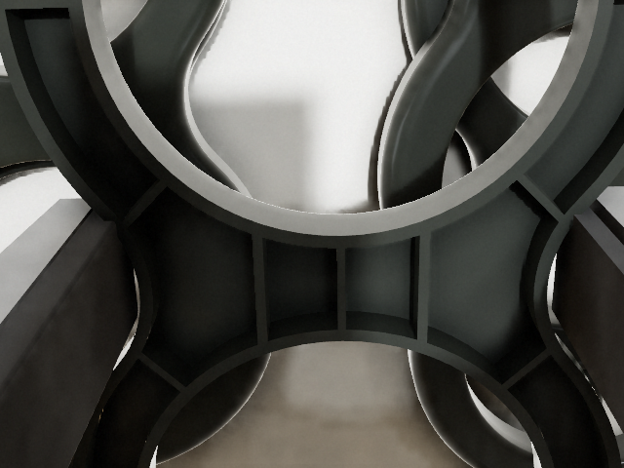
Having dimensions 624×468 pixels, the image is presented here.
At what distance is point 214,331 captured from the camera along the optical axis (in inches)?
3.39

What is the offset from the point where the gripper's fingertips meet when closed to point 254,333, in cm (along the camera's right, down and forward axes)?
(-0.9, 0.8, 0.1)

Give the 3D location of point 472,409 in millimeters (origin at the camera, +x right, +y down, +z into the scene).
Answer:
(26, 28, 131)

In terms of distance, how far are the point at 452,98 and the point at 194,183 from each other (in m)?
0.04

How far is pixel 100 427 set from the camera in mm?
91

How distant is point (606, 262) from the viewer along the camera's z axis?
0.07 m

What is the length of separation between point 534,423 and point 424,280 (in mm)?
20

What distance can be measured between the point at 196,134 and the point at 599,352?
6.2 centimetres

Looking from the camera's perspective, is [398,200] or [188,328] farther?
[398,200]

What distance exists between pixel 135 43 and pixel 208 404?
0.177 feet

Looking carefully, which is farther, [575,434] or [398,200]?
[398,200]

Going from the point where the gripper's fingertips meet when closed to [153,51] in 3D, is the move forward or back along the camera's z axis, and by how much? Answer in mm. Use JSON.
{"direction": "forward", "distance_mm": 18}

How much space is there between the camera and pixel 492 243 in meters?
0.08

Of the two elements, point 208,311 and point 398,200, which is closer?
point 208,311

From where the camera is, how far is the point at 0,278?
0.07m

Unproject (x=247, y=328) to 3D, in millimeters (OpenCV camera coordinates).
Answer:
(-7, 10, 86)

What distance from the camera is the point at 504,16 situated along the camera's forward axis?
101 mm

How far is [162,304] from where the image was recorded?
0.279 ft

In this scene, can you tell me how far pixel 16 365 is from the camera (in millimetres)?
53

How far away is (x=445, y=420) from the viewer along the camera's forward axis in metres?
0.13

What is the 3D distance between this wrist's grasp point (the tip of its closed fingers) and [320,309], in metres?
0.006

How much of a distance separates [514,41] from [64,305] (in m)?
0.07

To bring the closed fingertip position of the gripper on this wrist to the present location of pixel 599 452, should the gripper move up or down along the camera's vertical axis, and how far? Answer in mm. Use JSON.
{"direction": "down", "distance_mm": 22}

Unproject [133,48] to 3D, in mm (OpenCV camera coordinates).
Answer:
(-22, -23, 102)
